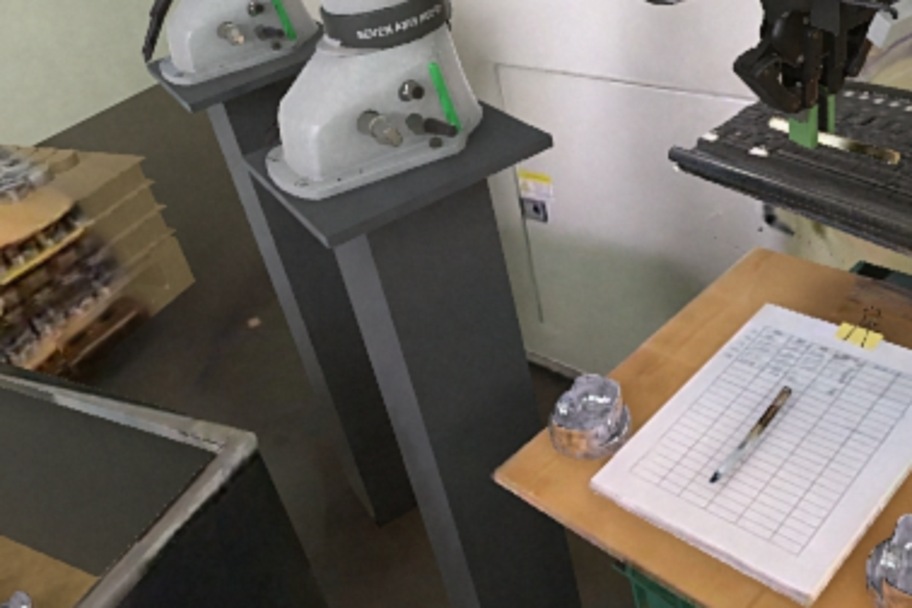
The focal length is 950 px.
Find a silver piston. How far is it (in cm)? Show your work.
Position in the image: (599, 418)
Opposite edges: (550, 417), (629, 417)
Apparent size = 629 - 550 = 79 px
Real size: about 7.7 cm
Depth = focal length * real size / apparent size = 950 * 7.7 / 79 = 92.6 cm
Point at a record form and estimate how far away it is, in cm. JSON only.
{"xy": [881, 423], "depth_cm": 83.6}
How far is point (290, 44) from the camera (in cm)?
127.1
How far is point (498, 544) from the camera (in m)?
1.15
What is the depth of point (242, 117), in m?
1.27
